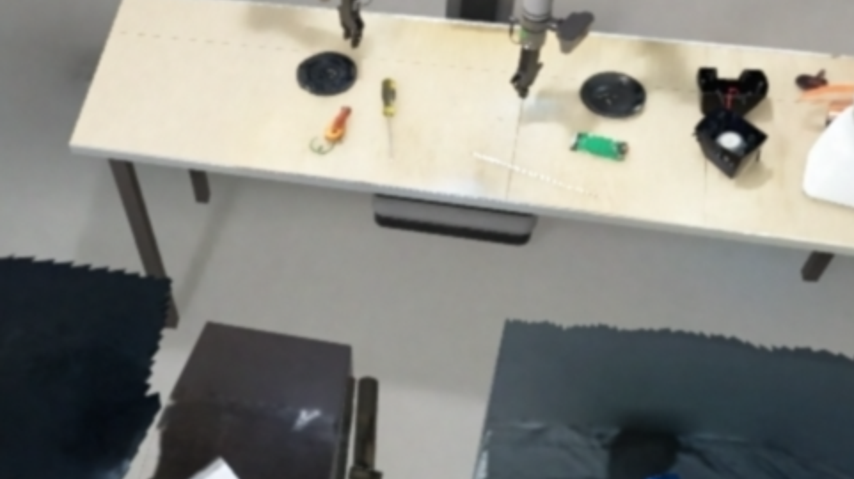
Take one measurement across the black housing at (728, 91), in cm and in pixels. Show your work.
Actual size ≈ 15.7 cm
Endpoints: (696, 90), (766, 93)
Size in pixels = √((766 - 696)² + (93 - 90)²) = 70 px
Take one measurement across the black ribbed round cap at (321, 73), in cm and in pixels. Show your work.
Actual size ≈ 14.3 cm
Endpoints: (296, 73), (356, 73)
Size in pixels = 356 - 296 = 60 px
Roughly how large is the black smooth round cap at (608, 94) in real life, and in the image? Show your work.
Actual size ≈ 15.0 cm
Endpoints: (579, 94), (646, 94)
Size in pixels = 646 - 579 = 67 px
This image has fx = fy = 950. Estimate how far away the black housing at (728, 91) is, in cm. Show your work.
Depth = focal length × actual size / size in pixels = 950 × 15.7 / 70 = 213.1 cm
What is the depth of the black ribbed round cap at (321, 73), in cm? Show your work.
Depth = focal length × actual size / size in pixels = 950 × 14.3 / 60 = 226.4 cm
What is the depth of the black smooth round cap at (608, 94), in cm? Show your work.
Depth = focal length × actual size / size in pixels = 950 × 15.0 / 67 = 212.7 cm
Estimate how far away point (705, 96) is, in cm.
206.3
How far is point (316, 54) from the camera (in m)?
2.293
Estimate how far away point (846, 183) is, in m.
1.911
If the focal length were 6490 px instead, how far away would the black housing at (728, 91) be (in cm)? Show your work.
Depth = focal length × actual size / size in pixels = 6490 × 15.7 / 70 = 1455.6 cm
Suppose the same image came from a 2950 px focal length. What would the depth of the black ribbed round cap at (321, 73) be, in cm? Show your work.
Depth = focal length × actual size / size in pixels = 2950 × 14.3 / 60 = 703.1 cm
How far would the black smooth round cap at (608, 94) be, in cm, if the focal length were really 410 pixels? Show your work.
Depth = focal length × actual size / size in pixels = 410 × 15.0 / 67 = 91.8 cm
